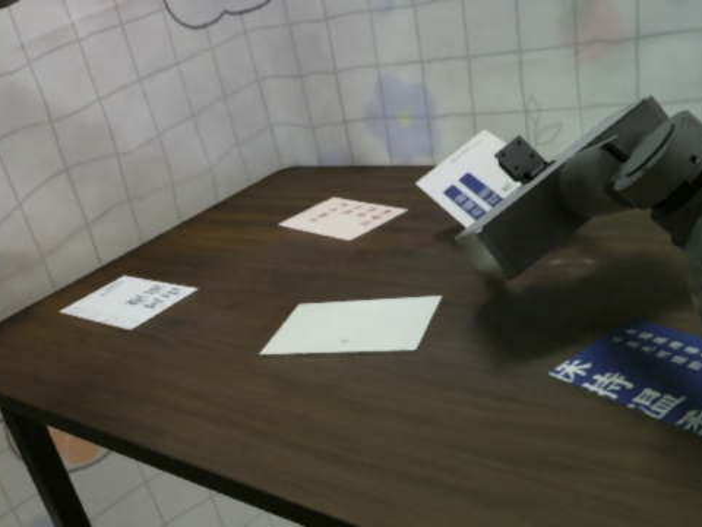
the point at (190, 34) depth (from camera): 42.6 inches.
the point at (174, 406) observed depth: 26.1 inches.
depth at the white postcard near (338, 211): 39.8 inches.
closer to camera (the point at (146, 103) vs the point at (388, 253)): The point at (388, 253).
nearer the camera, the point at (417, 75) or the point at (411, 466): The point at (411, 466).
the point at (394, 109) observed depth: 43.3 inches.
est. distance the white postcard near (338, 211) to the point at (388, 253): 7.0 inches.
